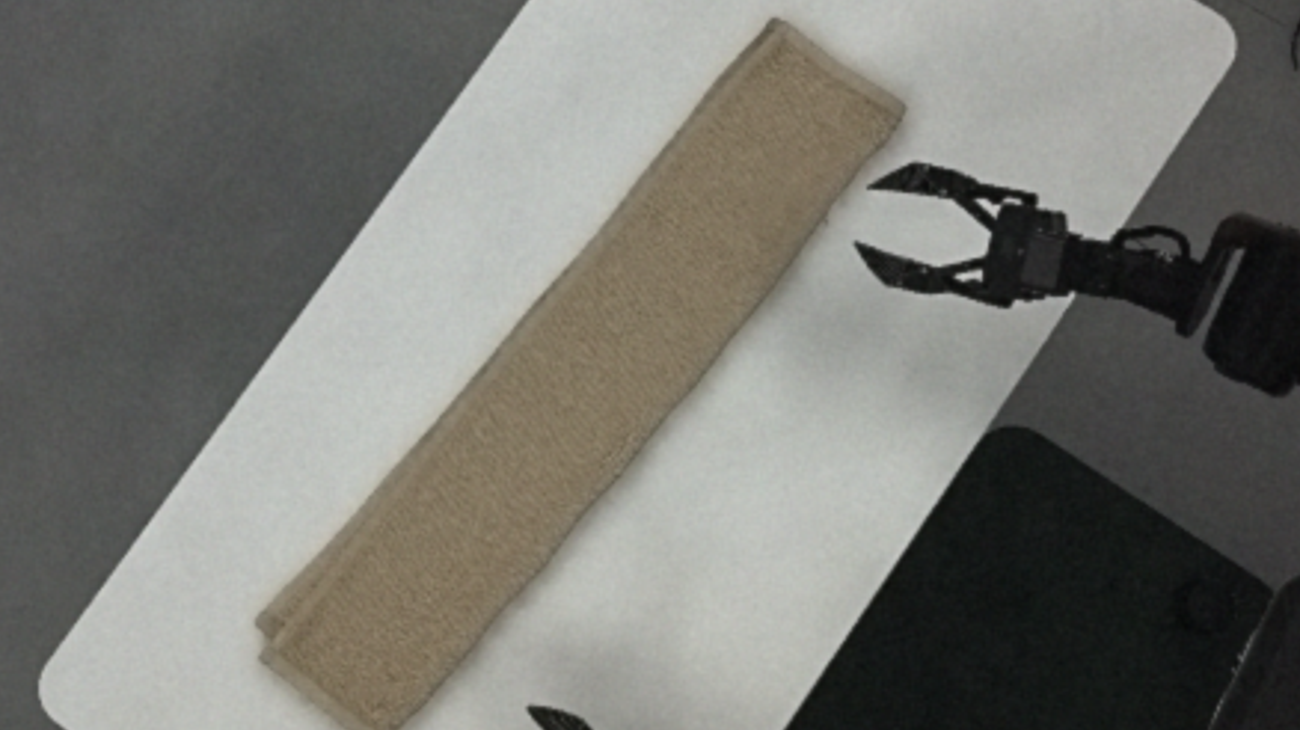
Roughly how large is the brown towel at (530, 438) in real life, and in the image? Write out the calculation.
Real span ≈ 79.2 cm
Endpoints: (309, 699), (847, 68)
Span in the image = √((847 - 309)² + (699 - 68)²) = 829 px
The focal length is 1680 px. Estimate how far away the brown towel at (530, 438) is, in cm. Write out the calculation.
Distance from the camera = focal length · real span / span in the image = 1680 · 79.2 / 829 = 160.5 cm
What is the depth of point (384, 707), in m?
1.556
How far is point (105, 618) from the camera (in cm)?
161.2
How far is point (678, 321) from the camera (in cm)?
160.4
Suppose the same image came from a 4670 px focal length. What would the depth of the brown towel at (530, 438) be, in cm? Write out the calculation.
Distance from the camera = focal length · real span / span in the image = 4670 · 79.2 / 829 = 446.2 cm
